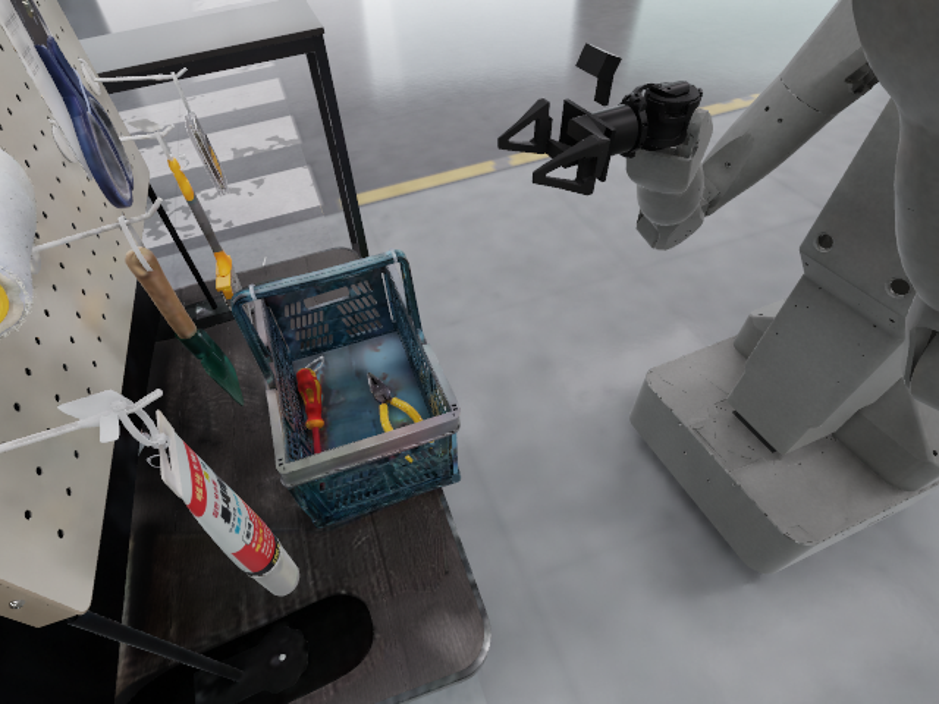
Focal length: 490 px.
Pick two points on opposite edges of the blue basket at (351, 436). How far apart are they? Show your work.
Physical span ≈ 19.9 cm
Edges: (268, 411), (439, 363)
Span in pixels = √((439 − 268)² + (411 − 363)²) = 178 px
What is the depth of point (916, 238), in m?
0.302
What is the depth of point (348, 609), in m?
0.536
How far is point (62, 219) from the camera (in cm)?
41.0
